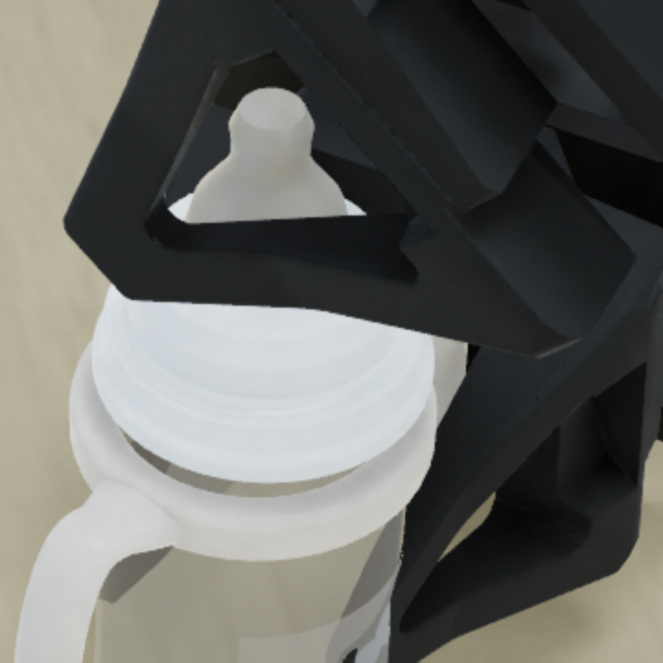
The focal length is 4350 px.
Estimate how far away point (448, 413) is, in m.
0.68
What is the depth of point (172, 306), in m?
0.64
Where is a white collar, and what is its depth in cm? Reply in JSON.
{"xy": [383, 400], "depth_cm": 63.8}
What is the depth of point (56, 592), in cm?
63.5
